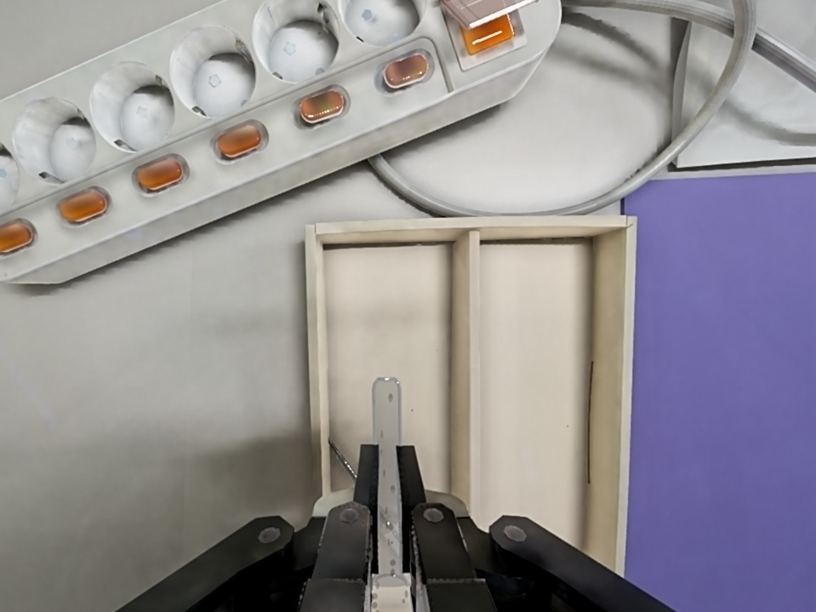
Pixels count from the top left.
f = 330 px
Operator question: how far should I jog the arm left/right and up/down to center on the white power strip @ (373,20)?
0.6 cm left, then 20.2 cm up

Operator question: how far should I jog the arm left/right and up/down to center on the power strip cord @ (741,27)?
16.9 cm right, then 19.3 cm up

Tell me whether the jaws would still fall short of the power strip cord @ (741,27) once pushed 3 cm along their axis. Yes or no?
yes

how far ahead along the gripper direction is the white power strip @ (373,20)
5.8 cm

